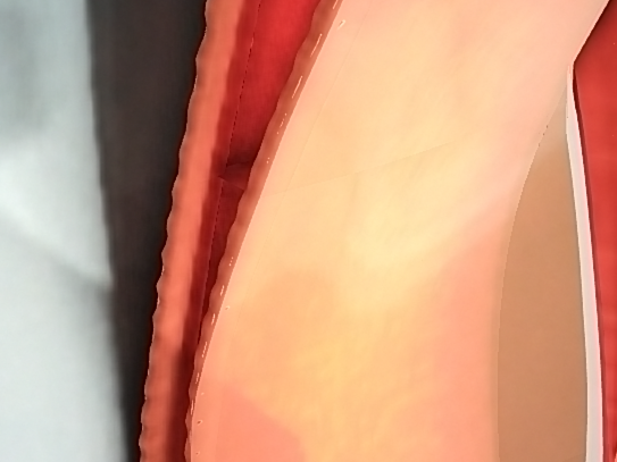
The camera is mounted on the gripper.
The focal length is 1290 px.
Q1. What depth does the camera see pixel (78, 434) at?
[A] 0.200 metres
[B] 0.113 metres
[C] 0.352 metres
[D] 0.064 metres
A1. [B]

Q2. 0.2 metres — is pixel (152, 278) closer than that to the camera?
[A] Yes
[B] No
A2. [A]

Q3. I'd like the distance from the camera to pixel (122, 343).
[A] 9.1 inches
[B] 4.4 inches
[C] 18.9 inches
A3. [B]

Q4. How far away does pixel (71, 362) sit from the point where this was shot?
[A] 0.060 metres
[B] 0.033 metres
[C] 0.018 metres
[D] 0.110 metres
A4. [D]

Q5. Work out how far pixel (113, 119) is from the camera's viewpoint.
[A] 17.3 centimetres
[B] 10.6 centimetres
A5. [B]

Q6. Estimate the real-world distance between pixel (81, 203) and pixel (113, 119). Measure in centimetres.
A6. 0.7 centimetres

